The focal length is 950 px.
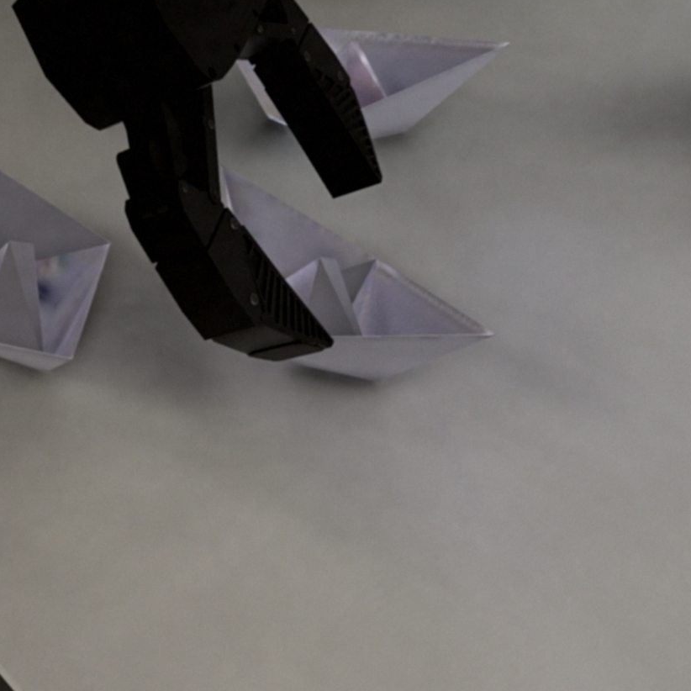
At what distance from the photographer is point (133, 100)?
32.9 cm

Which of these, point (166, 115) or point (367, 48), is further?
point (367, 48)

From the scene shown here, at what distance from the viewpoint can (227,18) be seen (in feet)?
1.108

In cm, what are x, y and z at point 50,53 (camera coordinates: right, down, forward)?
(-10.0, -10.0, 32.6)

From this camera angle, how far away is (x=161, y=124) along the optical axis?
0.326 metres

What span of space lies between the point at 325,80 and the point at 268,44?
0.117 ft

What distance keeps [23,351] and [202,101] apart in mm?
137

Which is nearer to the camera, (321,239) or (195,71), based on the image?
(195,71)

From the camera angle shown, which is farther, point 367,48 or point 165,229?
point 367,48

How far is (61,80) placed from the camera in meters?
0.331

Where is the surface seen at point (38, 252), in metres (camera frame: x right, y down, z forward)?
(-0.156, -0.047, 0.484)

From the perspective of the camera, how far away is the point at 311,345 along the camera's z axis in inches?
14.56

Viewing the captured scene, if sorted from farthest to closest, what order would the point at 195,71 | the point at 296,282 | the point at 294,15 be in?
the point at 296,282, the point at 294,15, the point at 195,71

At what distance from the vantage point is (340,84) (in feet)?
1.433

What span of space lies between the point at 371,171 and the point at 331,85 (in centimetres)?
4.4

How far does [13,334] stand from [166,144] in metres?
0.174

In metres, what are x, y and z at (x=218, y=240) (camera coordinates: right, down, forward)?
(-0.044, -0.036, 0.332)

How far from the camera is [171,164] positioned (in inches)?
12.76

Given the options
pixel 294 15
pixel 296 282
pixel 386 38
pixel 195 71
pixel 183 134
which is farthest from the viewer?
pixel 386 38

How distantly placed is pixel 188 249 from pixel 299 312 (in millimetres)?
57

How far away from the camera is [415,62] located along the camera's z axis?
57.3 centimetres

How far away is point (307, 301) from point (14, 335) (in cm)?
14.2

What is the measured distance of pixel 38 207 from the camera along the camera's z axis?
1.542 ft
